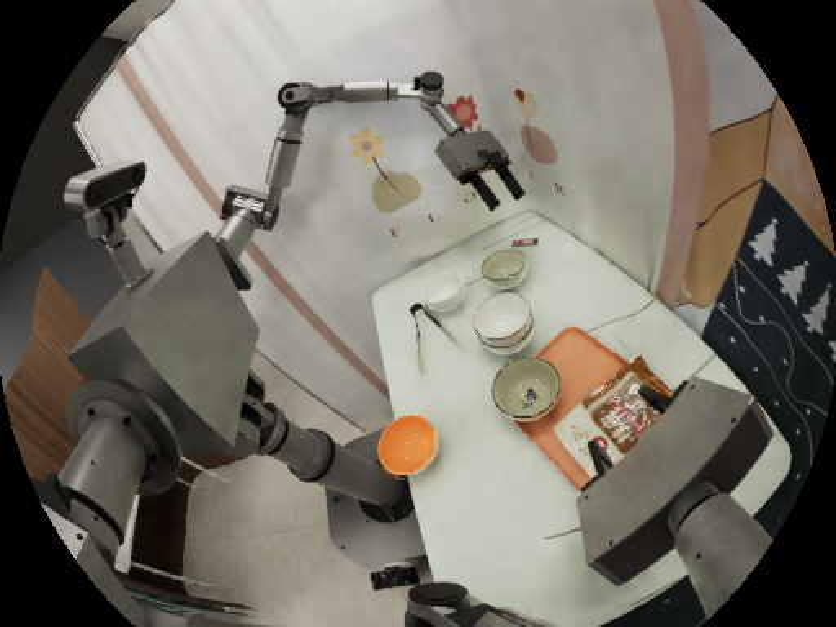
For the brown-rimmed white bowl seen at (510, 320), the width is eleven centimetres.
The width across the white bowl seen at (446, 293) works out to eleven centimetres.
